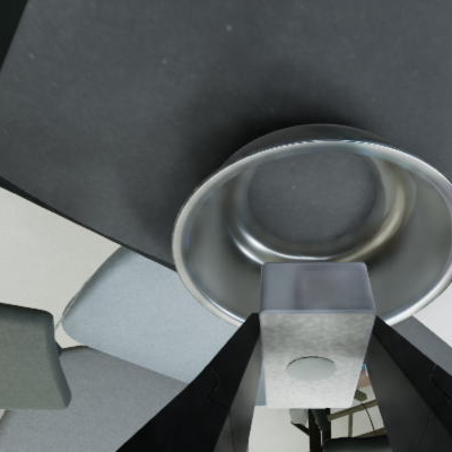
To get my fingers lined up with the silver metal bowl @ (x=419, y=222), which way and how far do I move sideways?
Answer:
2.2 in right
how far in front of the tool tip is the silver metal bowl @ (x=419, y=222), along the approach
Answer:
2.5 in
